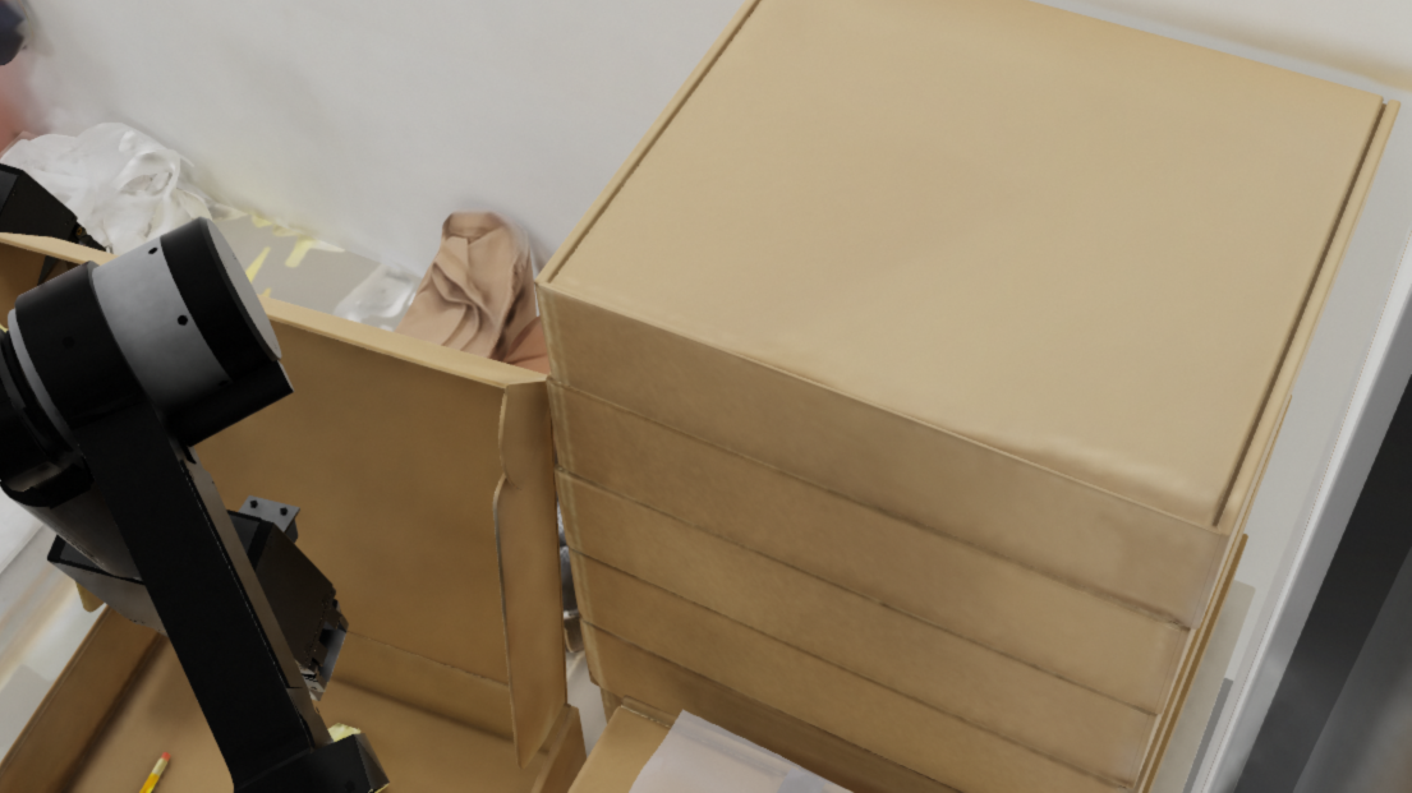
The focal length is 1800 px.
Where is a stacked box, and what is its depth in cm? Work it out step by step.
Pixel: (983, 676)
Opposite edges: (559, 507), (1148, 751)
Size in pixels = √((1148 - 559)² + (751 - 507)²) = 638 px
Actual size ≈ 37.0 cm
Distance from the camera = focal length × actual size / size in pixels = 1800 × 37.0 / 638 = 104.4 cm
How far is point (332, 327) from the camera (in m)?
1.046
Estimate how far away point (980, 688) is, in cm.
102.0
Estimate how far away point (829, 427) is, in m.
0.918
